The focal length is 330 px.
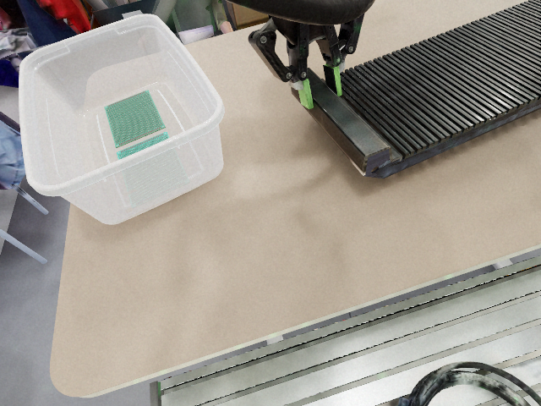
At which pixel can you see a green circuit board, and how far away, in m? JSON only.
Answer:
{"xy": [125, 121], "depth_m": 0.532}

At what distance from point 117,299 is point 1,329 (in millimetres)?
1400

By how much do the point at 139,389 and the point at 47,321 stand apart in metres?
0.511

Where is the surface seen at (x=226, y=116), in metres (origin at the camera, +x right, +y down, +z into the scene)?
(-0.070, -0.136, 0.516)

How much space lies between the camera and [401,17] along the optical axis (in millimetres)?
623

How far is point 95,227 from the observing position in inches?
16.42

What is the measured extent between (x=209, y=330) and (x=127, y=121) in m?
0.374

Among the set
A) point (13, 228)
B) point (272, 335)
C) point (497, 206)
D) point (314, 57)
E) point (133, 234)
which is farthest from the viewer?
point (13, 228)

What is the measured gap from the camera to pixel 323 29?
0.358 metres

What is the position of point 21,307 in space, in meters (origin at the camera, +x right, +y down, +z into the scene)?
(-1.040, 0.436, 1.373)

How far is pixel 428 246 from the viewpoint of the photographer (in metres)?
0.342

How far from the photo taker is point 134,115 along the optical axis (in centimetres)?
53.9

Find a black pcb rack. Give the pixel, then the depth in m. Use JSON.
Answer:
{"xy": [422, 117], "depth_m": 0.391}

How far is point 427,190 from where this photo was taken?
15.09 inches

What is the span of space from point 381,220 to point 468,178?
0.391 feet

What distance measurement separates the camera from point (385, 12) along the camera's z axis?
25.32 inches

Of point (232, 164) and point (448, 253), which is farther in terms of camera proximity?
point (232, 164)

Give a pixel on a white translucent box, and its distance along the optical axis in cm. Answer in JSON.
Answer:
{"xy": [119, 67], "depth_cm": 55.8}

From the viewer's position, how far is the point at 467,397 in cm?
36.8

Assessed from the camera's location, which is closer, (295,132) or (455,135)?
(455,135)
